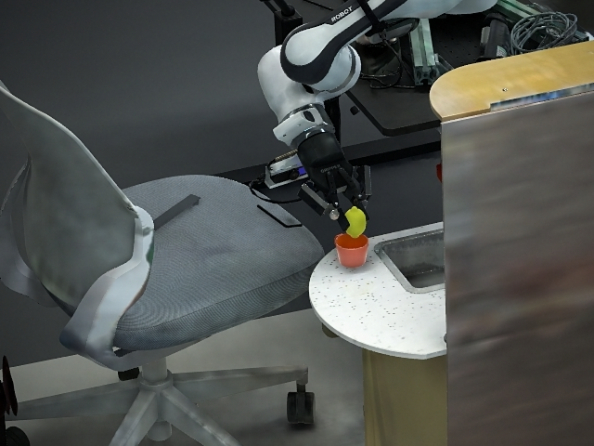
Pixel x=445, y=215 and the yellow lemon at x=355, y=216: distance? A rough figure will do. 1 foot.
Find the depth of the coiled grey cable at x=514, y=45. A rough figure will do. 15 feet.
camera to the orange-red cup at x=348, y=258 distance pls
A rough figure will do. 13 feet.
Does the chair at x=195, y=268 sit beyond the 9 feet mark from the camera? Yes.
